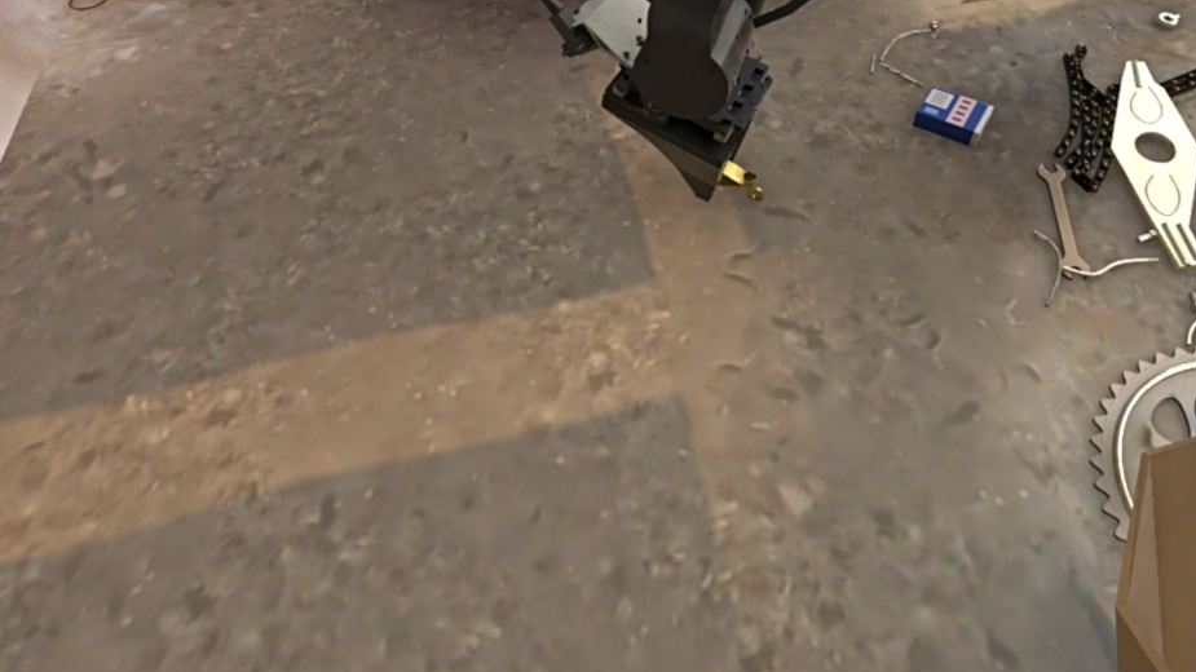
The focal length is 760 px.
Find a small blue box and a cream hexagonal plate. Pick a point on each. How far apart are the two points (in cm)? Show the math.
Small blue box: pixel (944, 109), depth ≈ 66.2 cm
Cream hexagonal plate: pixel (1148, 114), depth ≈ 65.6 cm
Gap across the image ≈ 17.5 cm
Depth gap = 66.2 - 65.6 = 0.6 cm
Straight-line distance = √(gap across the image² + depth gap²) = √(17.5² + 0.6²) = 17.5 cm
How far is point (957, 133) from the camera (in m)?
0.654
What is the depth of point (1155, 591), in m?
0.312
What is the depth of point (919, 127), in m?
0.671
